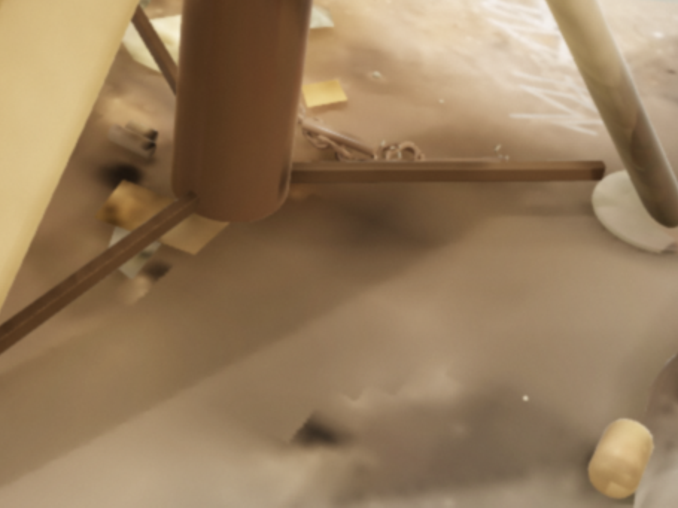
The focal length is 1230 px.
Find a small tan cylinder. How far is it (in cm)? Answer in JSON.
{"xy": [619, 477], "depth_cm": 31.6}
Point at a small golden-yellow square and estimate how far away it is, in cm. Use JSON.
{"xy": [336, 94], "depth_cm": 45.0}
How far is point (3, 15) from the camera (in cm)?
27.7
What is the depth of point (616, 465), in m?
0.316
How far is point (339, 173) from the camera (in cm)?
38.5
